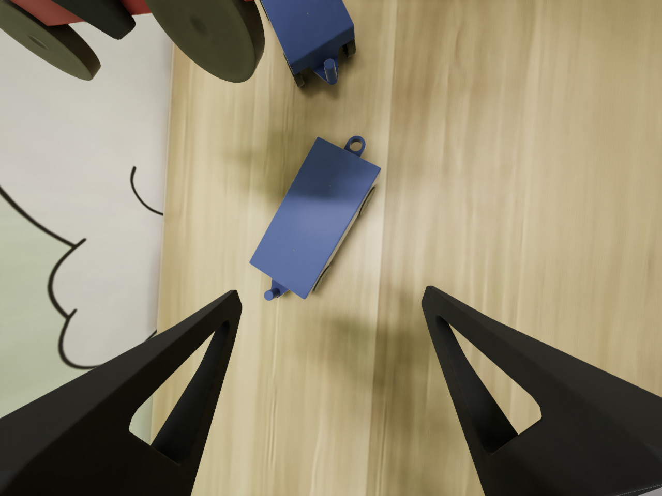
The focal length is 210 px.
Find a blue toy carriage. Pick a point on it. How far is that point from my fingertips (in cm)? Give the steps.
Where the fingertips would meet: at (332, 297), depth ~ 11.1 cm
Blue toy carriage: at (332, 179), depth ~ 20.2 cm
Forward = object depth - fingertip depth = 20.2 - 11.1 = 9.1 cm
Right of the fingertips ~ 0.1 cm
Down from the fingertips ~ -9.3 cm
Total distance = sqrt(forward**2 + right**2 + down**2) = sqrt(9.1**2 + 0.1**2 + (-9.3)**2) = 13.0 cm
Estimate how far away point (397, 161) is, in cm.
23.5
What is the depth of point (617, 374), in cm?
19.6
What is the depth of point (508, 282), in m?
0.213
